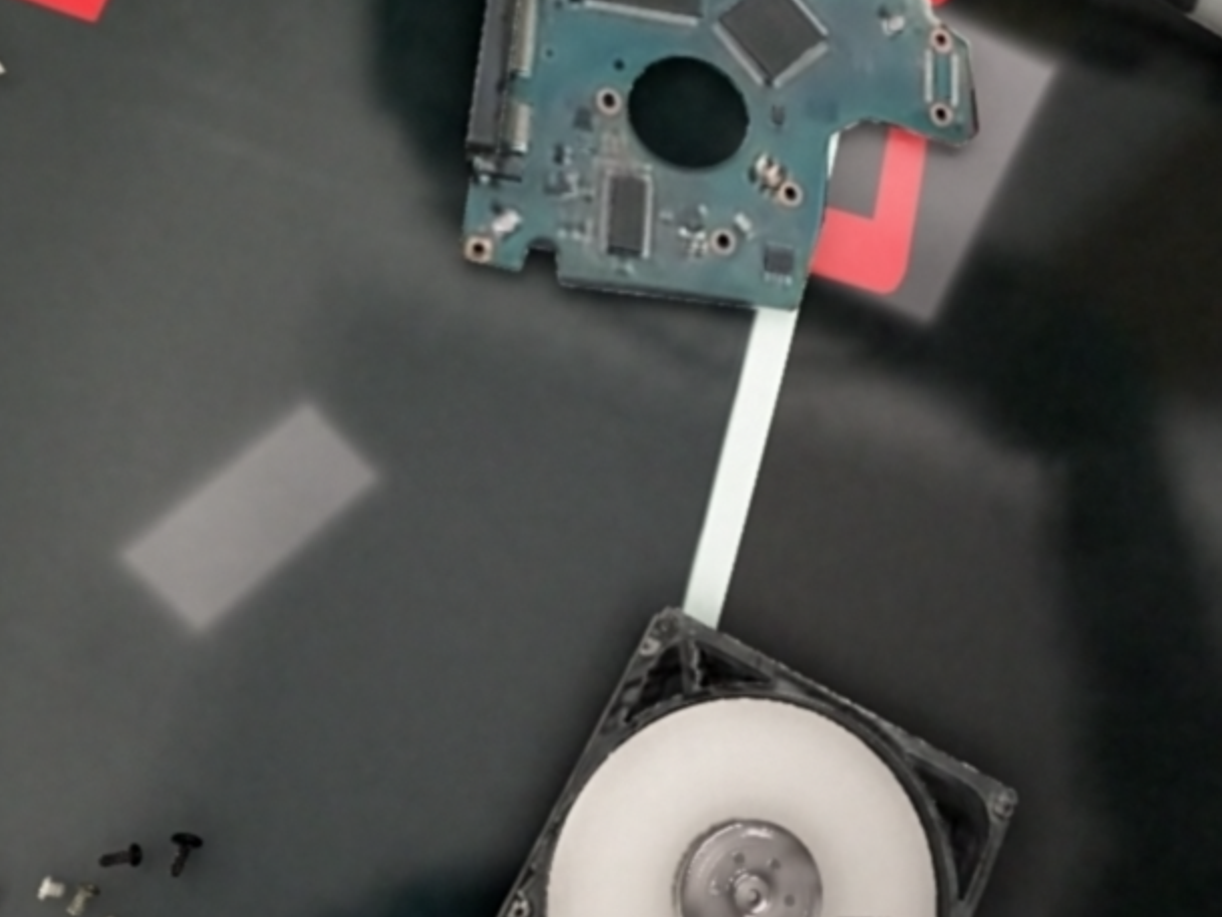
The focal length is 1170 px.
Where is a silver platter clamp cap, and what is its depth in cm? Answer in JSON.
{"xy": [761, 885], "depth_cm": 18.7}
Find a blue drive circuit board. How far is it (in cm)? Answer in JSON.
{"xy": [671, 217], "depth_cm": 21.8}
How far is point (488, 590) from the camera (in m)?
0.197
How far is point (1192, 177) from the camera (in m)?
0.250
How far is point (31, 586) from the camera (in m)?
0.182
